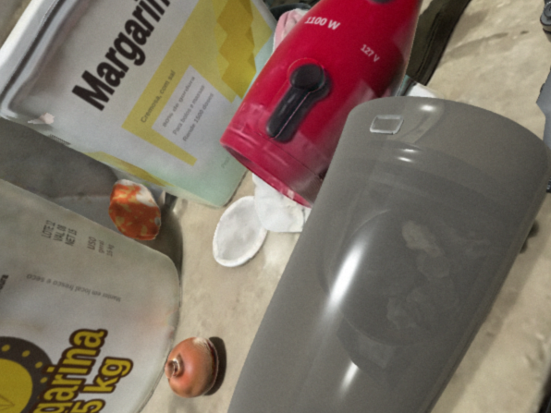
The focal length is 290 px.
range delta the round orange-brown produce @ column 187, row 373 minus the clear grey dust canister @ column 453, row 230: 5.3 inches.
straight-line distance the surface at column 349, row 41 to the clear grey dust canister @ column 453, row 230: 6.6 inches.
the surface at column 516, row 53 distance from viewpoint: 8.8 inches.
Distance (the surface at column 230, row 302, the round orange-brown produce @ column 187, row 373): 3.0 inches.
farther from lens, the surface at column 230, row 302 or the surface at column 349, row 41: The surface at column 230, row 302.
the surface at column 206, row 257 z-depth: 14.7 inches.
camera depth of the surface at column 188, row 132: 13.0 inches.
